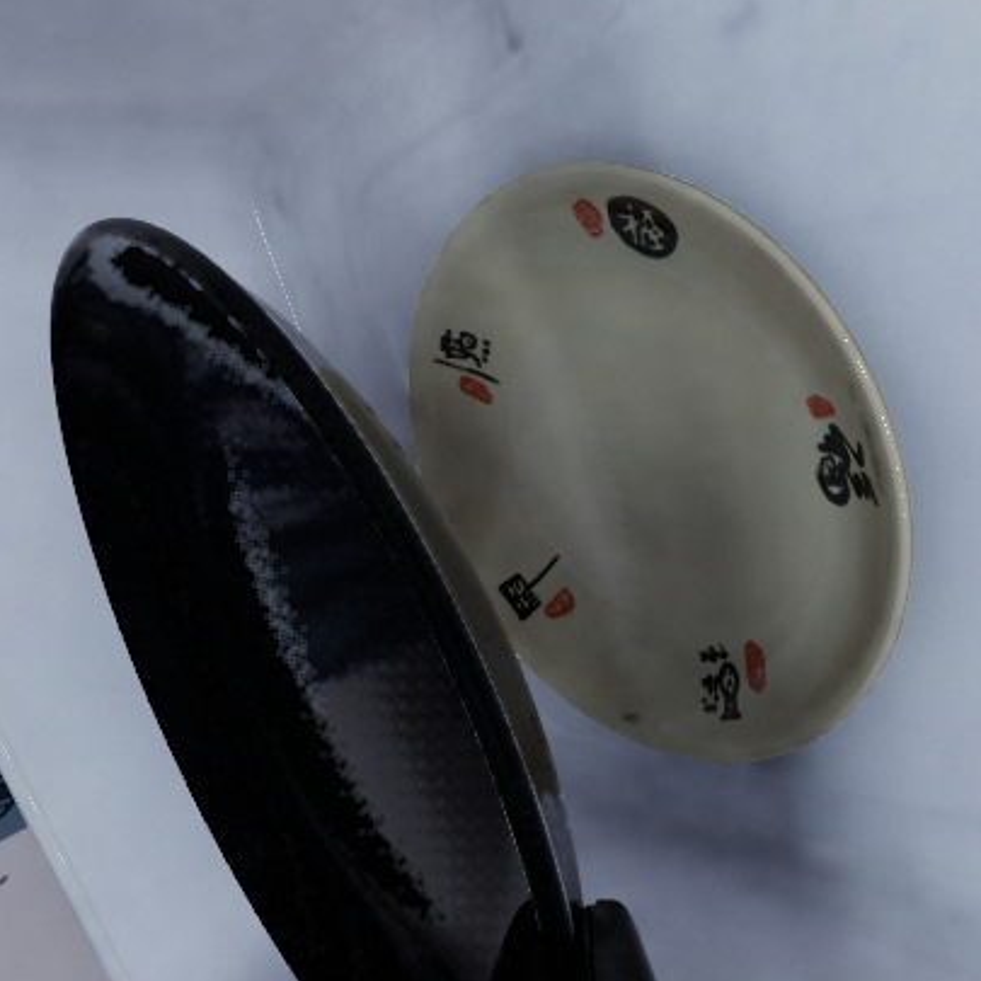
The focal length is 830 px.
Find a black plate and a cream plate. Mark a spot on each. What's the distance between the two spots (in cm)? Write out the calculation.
Black plate: at (381, 848), depth ≈ 15.5 cm
Cream plate: at (640, 340), depth ≈ 19.9 cm
Difference across the image ≈ 11.7 cm
Depth difference = 19.9 - 15.5 = 4.4 cm
Distance = √(difference across the image² + depth difference²) = √(11.7² + 4.4²) = 12.5 cm
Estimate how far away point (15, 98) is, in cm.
21.5
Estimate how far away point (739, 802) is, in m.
0.24
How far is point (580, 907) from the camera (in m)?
0.09
